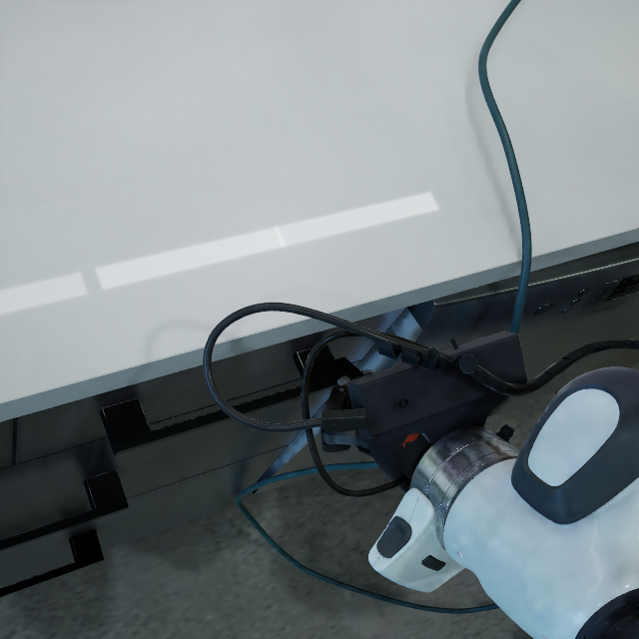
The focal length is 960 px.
Looking through the camera, the spot at pixel x=30, y=196 is about 0.739 meters away.
From where the picture was taken, the spot at pixel x=275, y=274 is about 0.773 meters away.
Out of the spot at pixel x=173, y=18 and the spot at pixel x=91, y=587, closest to the camera is the spot at pixel x=173, y=18.
In this image, the depth of the spot at pixel x=83, y=442 is roughly 0.875 meters.
